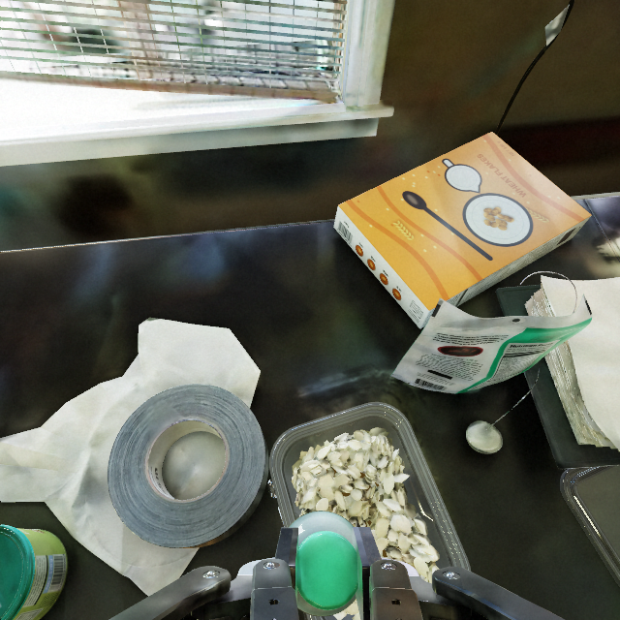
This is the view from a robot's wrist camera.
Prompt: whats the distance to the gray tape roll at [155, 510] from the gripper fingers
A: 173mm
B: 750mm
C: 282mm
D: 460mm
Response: C

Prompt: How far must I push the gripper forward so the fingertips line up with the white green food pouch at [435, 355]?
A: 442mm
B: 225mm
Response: B

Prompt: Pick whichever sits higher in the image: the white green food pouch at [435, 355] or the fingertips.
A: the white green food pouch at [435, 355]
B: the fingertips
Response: A

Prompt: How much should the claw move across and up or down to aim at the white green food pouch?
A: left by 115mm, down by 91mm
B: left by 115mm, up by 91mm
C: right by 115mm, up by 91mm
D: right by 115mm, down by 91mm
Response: C

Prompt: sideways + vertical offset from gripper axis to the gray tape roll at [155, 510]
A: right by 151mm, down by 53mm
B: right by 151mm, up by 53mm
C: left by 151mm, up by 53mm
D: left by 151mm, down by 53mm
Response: D

